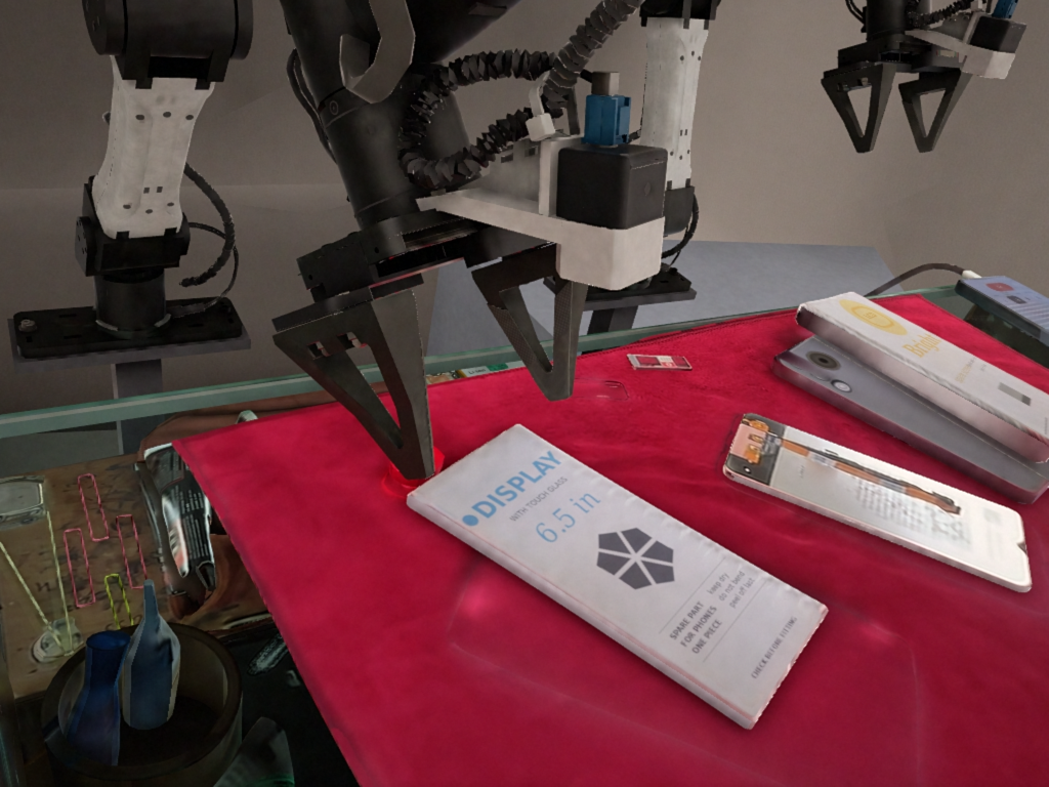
- What is the longest dimension of the white display box at <498, 491>? Answer in a sentence.
- The physical length of the white display box at <498, 491> comes to roughly 6.9 inches.
- Which is the far one, the white lcd box at <943, 367> or the charging phone at <1033, 323>? Answer in a sentence.
- Measured from the camera, the farther of the white lcd box at <943, 367> and the charging phone at <1033, 323> is the charging phone.
- So how far away from us is the replacement screen at <1001, 546> in this picture? Answer in a sentence.
- The replacement screen at <1001, 546> appears at a camera distance of 17.2 inches.
- Tell me how far into the scene the white display box at <498, 491> sits, measured from the camera. Answer in a sentence.
- By my estimate, the white display box at <498, 491> is 15.4 inches from the camera.
